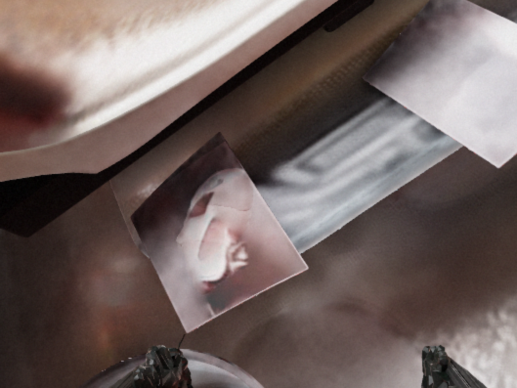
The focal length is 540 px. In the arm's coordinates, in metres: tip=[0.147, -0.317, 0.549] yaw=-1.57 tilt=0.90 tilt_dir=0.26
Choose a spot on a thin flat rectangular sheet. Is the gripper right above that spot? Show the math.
Thin flat rectangular sheet: pixel (476, 76)
Where the gripper would land: below the picture
Error right in the picture: about 0.044 m
Error up in the picture: about 0.228 m
Picture right, in the arm's axes = (cos(yaw), sin(yaw)) = (cos(-1.57), sin(-1.57)) = (0.001, -1.000)
Picture up, in the arm's axes = (-sin(yaw), cos(yaw)) = (1.000, 0.001)
Move = error right * picture right + error up * picture up = 0.044 * (0.001, -1.000) + 0.228 * (1.000, 0.001) = (0.228, -0.044) m
New position = tip + move = (0.147, -0.317) + (0.228, -0.044) = (0.375, -0.361) m
Length of the move = sqrt(0.228^2 + (-0.044)^2) = 0.232 m
Lined up (within 0.02 m)? 0.232 >= 0.02, so no
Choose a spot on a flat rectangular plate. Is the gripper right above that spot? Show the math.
Flat rectangular plate: pixel (150, 221)
Where the gripper would land: below the picture
Error right in the picture: about -0.214 m
Error up in the picture: about 0.146 m
Picture right, in the arm's axes = (cos(yaw), sin(yaw)) = (cos(-1.57), sin(-1.57)) = (0.001, -1.000)
Picture up, in the arm's axes = (-sin(yaw), cos(yaw)) = (1.000, 0.001)
Move = error right * picture right + error up * picture up = -0.214 * (0.001, -1.000) + 0.146 * (1.000, 0.001) = (0.146, 0.214) m
New position = tip + move = (0.147, -0.317) + (0.146, 0.214) = (0.293, -0.103) m
Length of the move = sqrt(0.146^2 + 0.214^2) = 0.259 m
Lined up (within 0.02 m)? 0.259 >= 0.02, so no
